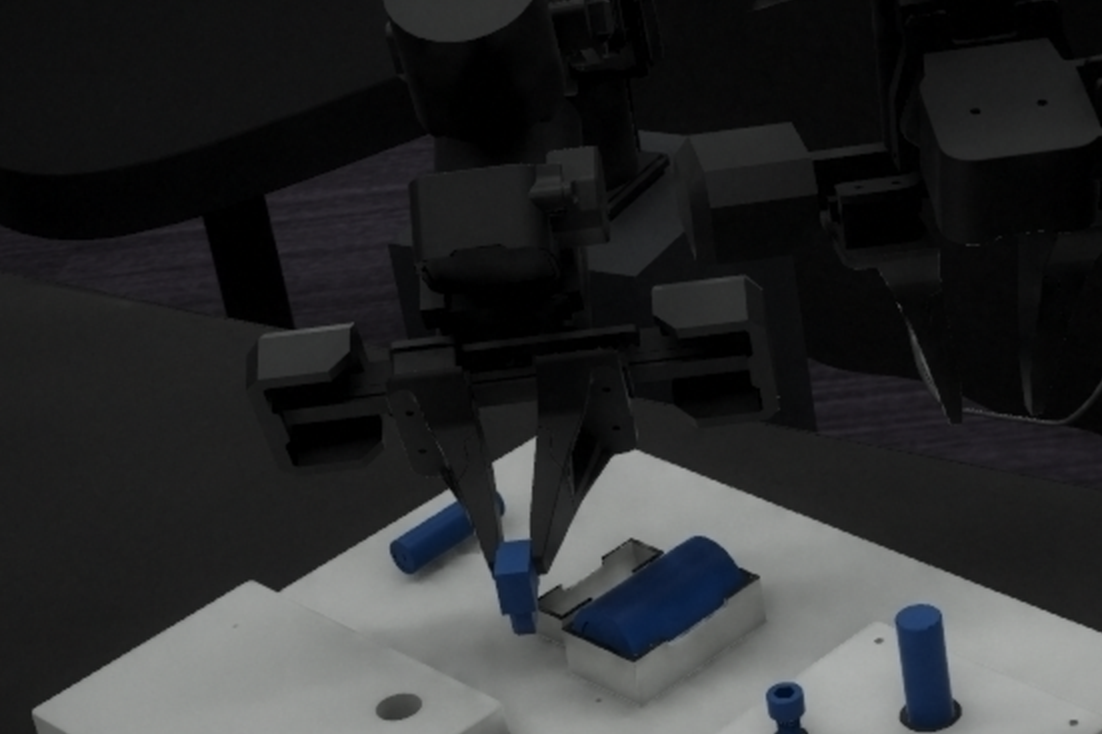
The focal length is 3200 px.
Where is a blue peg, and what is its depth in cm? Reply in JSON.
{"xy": [913, 627], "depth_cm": 108.5}
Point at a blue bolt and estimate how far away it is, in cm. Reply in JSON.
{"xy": [787, 699], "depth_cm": 109.7}
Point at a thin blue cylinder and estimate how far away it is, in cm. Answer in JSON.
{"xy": [427, 539], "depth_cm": 125.2}
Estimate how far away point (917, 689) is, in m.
1.096
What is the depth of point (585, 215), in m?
1.109
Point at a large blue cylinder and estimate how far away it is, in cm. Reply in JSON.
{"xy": [687, 589], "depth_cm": 116.5}
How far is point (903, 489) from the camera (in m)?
1.275
